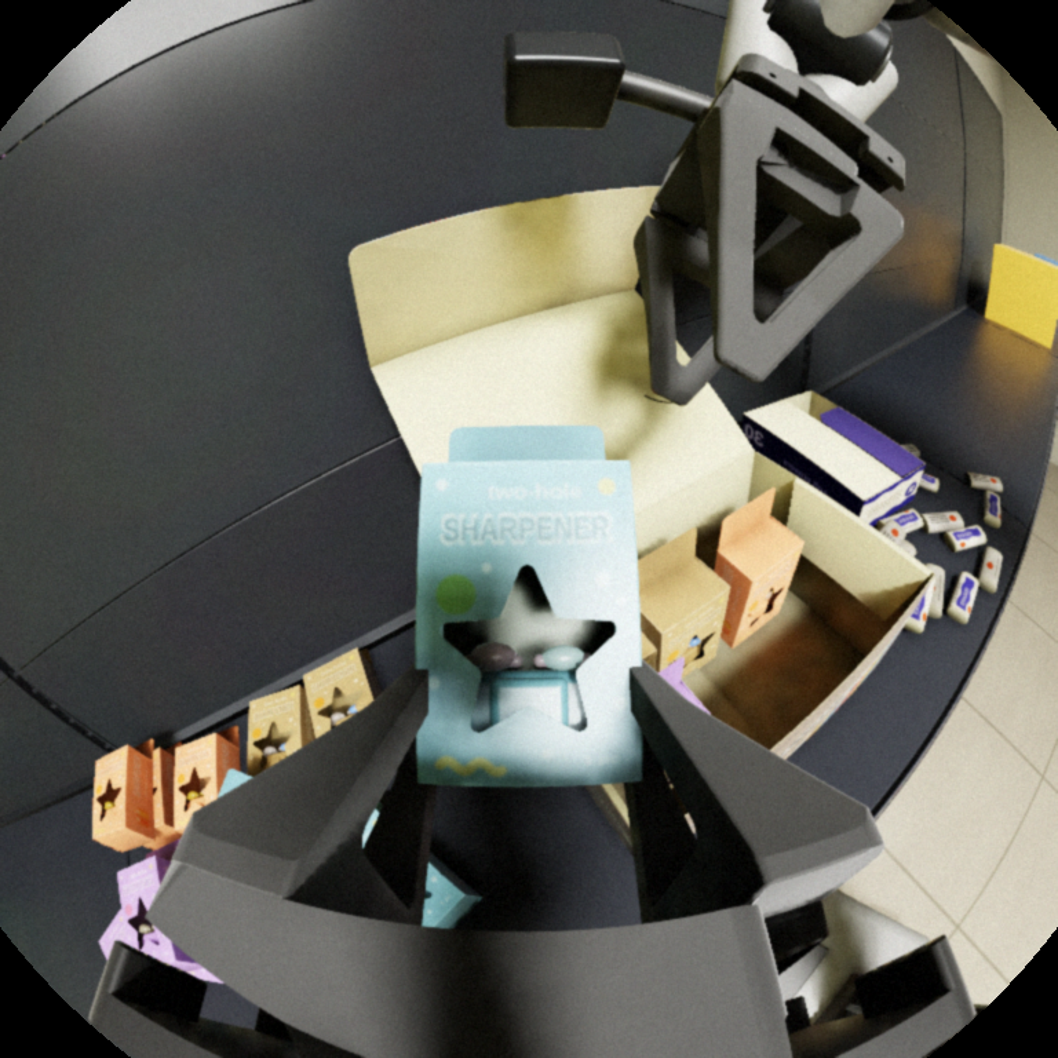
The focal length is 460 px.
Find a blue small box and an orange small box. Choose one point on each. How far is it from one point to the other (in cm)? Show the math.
Blue small box: pixel (498, 548), depth ~ 10.3 cm
Orange small box: pixel (755, 573), depth ~ 24.2 cm
Gap in the image plane ~ 14.0 cm
Depth gap = 24.2 - 10.3 = 13.9 cm
Straight-line distance = sqrt(gap in the image plane**2 + depth gap**2) = sqrt(14.0**2 + 13.9**2) = 19.7 cm
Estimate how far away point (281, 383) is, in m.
0.237
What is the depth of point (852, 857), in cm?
3.4
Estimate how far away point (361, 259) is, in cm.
17.1
